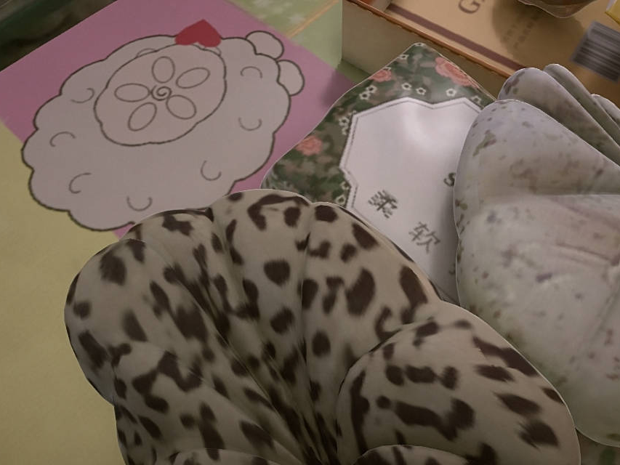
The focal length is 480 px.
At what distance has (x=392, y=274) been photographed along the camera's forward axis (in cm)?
9.1

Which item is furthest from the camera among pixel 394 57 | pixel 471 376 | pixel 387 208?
pixel 394 57

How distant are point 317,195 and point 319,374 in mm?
76

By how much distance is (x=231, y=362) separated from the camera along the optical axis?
95mm

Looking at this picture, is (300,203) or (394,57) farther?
(394,57)

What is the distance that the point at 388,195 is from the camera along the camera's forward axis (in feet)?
0.494

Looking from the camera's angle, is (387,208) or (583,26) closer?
(387,208)

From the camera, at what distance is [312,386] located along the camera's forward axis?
0.090m

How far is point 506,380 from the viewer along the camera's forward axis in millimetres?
78

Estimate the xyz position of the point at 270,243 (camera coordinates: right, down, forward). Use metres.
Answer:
(-0.008, 0.002, 0.093)

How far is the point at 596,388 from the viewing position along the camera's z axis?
0.360ft

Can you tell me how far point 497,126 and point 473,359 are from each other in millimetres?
73

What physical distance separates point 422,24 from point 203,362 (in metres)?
0.224

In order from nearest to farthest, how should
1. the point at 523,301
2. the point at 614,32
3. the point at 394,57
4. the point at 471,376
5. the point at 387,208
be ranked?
the point at 471,376 < the point at 523,301 < the point at 387,208 < the point at 394,57 < the point at 614,32

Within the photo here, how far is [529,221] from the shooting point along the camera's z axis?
125 millimetres

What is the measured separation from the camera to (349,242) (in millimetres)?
91

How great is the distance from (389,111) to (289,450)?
11.1 cm

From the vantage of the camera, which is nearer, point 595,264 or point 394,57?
point 595,264

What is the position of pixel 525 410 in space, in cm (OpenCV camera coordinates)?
(3.4, 2.8, 7.6)

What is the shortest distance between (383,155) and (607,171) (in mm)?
63

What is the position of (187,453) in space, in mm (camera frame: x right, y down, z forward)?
(-22, 40, 87)

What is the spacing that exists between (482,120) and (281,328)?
84mm

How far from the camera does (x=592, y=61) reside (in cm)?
24.5
